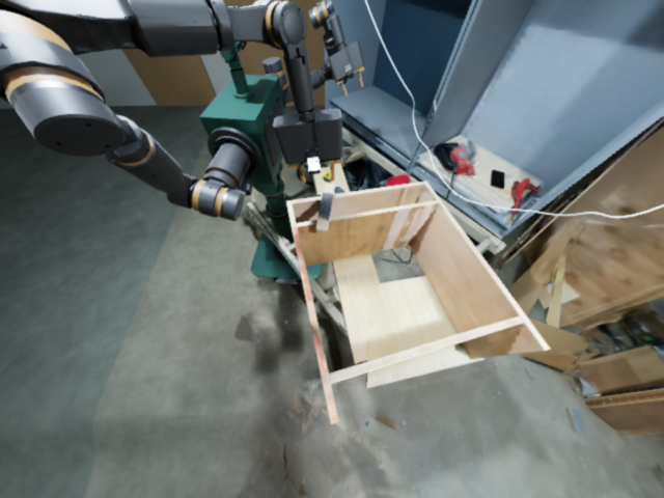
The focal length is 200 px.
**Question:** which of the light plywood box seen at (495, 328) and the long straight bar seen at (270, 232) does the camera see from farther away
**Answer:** the long straight bar

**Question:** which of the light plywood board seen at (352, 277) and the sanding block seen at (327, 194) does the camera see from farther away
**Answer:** the light plywood board

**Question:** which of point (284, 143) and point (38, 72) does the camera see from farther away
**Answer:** point (284, 143)

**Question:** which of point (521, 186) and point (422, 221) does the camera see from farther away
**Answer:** point (521, 186)

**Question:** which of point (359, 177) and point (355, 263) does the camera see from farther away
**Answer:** point (359, 177)

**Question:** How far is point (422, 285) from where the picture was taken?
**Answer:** 33.8 in

